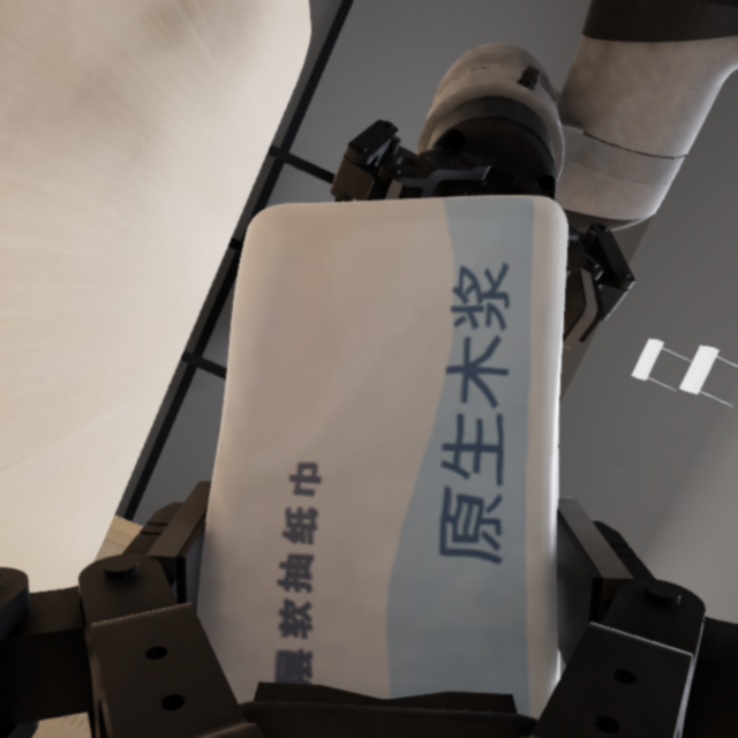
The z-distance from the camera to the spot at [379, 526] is 12 cm.
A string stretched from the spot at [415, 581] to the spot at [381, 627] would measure 1 cm.
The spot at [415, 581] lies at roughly 12 cm from the camera.
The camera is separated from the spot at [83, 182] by 34 cm.
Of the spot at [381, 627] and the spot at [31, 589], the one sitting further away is the spot at [31, 589].
